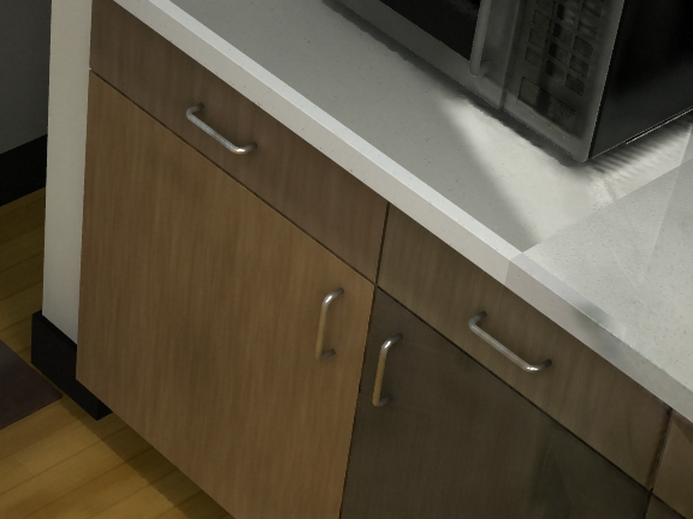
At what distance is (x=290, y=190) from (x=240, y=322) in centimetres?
26.4

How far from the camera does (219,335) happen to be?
2902 millimetres

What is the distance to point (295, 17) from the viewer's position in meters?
2.684

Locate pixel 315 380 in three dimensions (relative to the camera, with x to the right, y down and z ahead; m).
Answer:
(-0.039, 0.152, 2.776)

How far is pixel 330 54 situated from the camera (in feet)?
8.628

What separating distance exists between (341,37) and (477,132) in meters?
0.233

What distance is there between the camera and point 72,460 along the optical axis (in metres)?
3.244

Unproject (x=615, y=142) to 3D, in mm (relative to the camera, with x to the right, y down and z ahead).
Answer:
(305, -133, 2502)

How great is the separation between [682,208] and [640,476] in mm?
309

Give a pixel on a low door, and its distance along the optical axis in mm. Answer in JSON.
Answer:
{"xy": [203, 264], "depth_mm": 2864}

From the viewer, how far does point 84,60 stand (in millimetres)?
2977

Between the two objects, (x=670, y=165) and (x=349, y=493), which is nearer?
(x=670, y=165)

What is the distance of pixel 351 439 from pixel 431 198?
0.457 m

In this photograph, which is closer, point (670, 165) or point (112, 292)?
point (670, 165)

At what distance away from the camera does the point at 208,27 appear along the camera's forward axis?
2647 millimetres

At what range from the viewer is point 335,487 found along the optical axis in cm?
283.8

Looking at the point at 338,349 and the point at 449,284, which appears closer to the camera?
the point at 449,284

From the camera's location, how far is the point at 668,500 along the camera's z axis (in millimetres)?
2370
